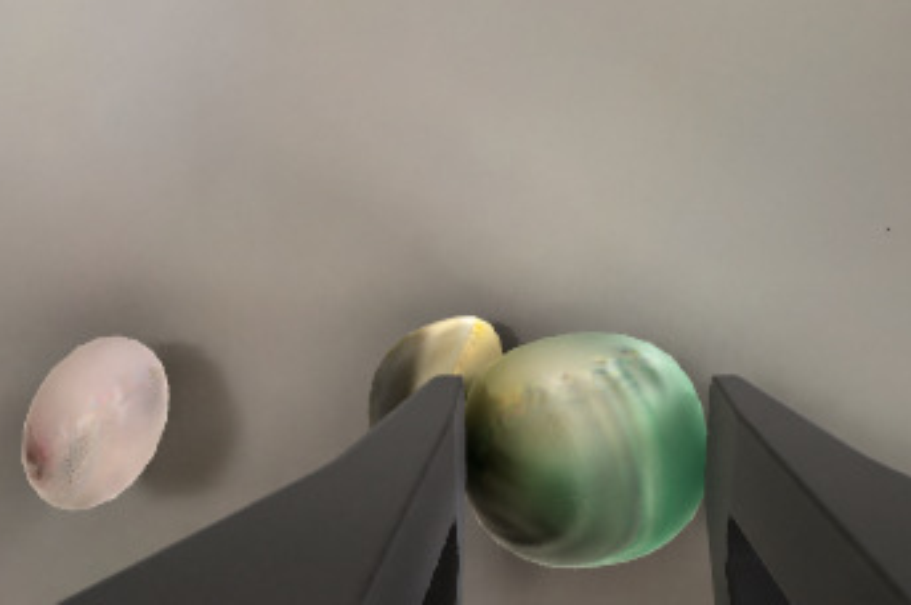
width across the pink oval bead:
0.5 inches.
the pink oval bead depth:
5.4 inches.
